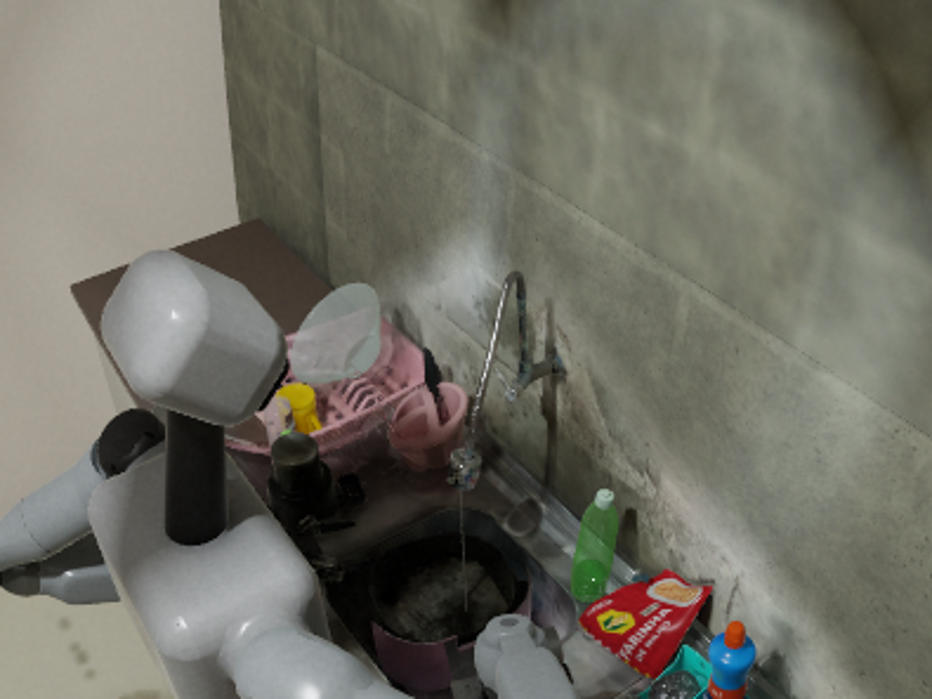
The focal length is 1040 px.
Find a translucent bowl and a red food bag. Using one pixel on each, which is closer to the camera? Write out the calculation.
Translucent bowl: at (324, 343), depth ≈ 199.4 cm
Red food bag: at (624, 615), depth ≈ 162.0 cm
Comparison: 162.0 < 199.4
Answer: red food bag
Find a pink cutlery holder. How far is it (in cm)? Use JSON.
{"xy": [409, 416], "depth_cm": 192.0}
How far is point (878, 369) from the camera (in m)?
1.183
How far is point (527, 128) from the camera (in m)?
1.597
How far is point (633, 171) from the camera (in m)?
1.426
